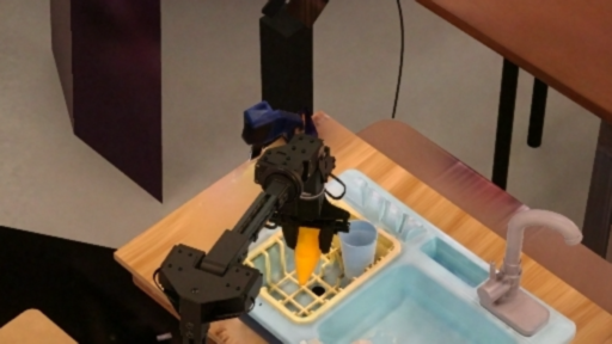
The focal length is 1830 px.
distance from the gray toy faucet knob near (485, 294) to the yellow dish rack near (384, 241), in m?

0.18

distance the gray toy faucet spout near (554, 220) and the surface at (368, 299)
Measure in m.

0.28

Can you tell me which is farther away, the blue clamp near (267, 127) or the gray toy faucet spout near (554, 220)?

blue clamp

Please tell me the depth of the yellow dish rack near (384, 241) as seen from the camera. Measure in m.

2.34

